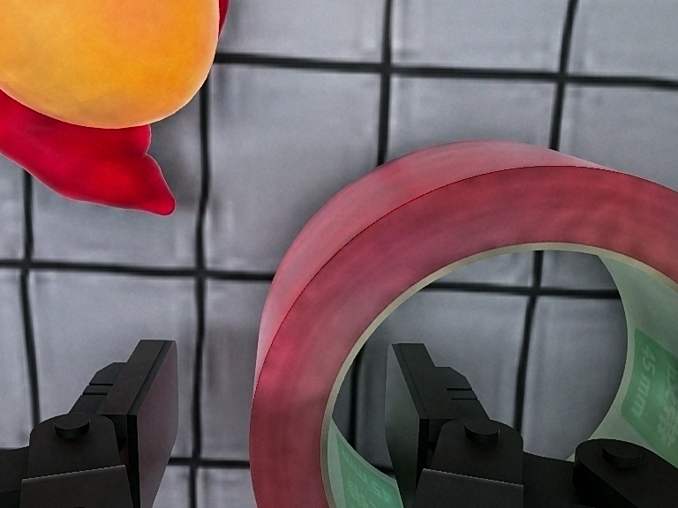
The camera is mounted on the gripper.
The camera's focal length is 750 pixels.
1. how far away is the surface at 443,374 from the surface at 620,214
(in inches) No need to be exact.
around 2 in
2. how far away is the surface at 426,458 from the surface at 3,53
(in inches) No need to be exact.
around 4 in
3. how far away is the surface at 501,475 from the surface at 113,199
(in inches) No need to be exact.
around 3 in
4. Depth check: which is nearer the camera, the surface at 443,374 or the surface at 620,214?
the surface at 620,214
